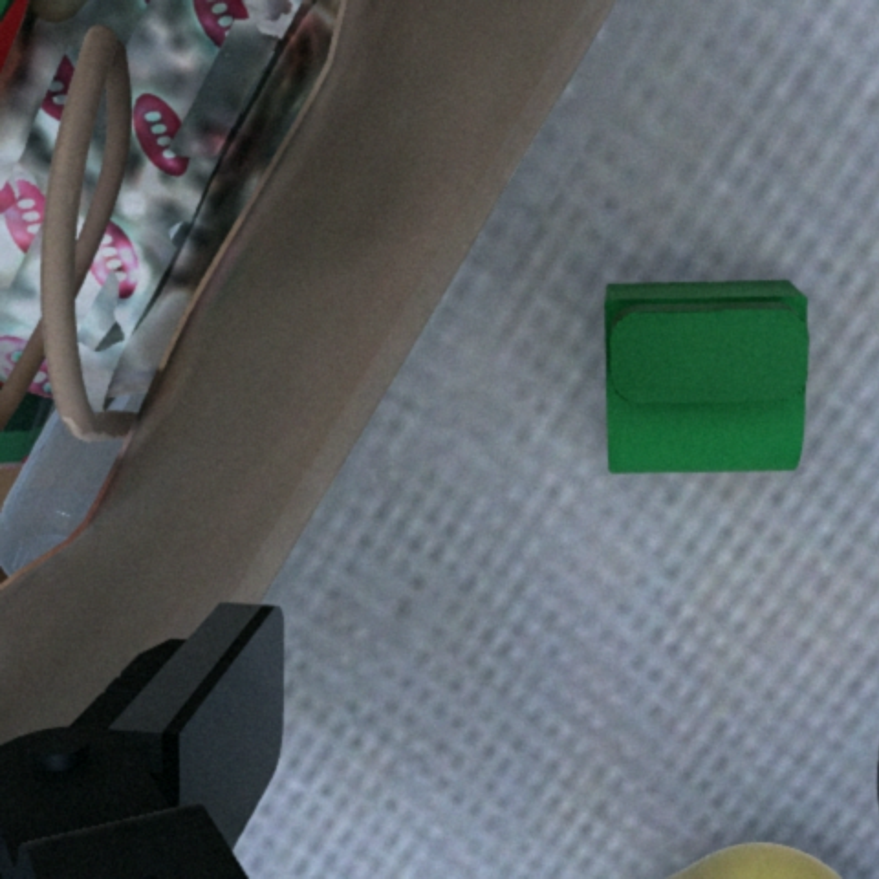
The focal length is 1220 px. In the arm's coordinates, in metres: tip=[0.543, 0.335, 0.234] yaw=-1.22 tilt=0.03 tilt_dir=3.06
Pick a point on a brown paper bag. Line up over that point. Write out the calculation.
Brown paper bag: pixel (368, 262)
Where the gripper would land: (608, 353)
Error right in the picture ≈ -0.046 m
Error up in the picture ≈ 0.041 m
Picture right, in the arm's axes = (cos(yaw), sin(yaw)) = (cos(-1.22), sin(-1.22)) = (0.344, -0.939)
Picture up, in the arm's axes = (-sin(yaw), cos(yaw)) = (0.939, 0.344)
Move = error right · picture right + error up · picture up = -0.046 · (0.344, -0.939) + 0.041 · (0.939, 0.344) = (0.023, 0.057) m
Goal = tip + move = (0.543, 0.335) + (0.023, 0.057) = (0.566, 0.392) m
Distance to move = √(0.023² + 0.057²) = 0.061 m
Lined up before the move (within 0.02 m)? 0.061 ≥ 0.02, so no
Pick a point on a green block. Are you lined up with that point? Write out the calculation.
Green block: pixel (689, 356)
Where the gripper would land: (608, 353)
Error right in the picture ≈ 0.024 m
Error up in the picture ≈ 0.004 m
Picture right, in the arm's axes = (cos(yaw), sin(yaw)) = (cos(-1.22), sin(-1.22)) = (0.344, -0.939)
Picture up, in the arm's axes = (-sin(yaw), cos(yaw)) = (0.939, 0.344)
Move = error right · picture right + error up · picture up = 0.024 · (0.344, -0.939) + 0.004 · (0.939, 0.344) = (0.012, -0.021) m
Goal = tip + move = (0.543, 0.335) + (0.012, -0.021) = (0.555, 0.314) m
Distance to move = √(0.012² + (-0.021)²) = 0.024 m
Lined up (within 0.02 m)? 0.024 ≥ 0.02, so no
